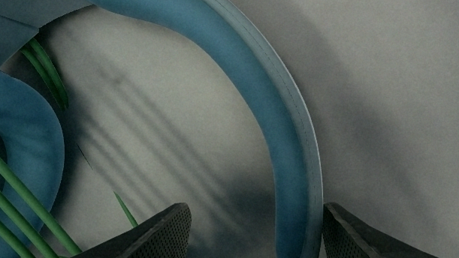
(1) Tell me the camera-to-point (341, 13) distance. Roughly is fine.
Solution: 0.15 m.
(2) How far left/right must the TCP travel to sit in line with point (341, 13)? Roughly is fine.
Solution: Right: 0.04 m.
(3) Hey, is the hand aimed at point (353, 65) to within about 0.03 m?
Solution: No.
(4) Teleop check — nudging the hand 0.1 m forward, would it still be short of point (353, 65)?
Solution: No.
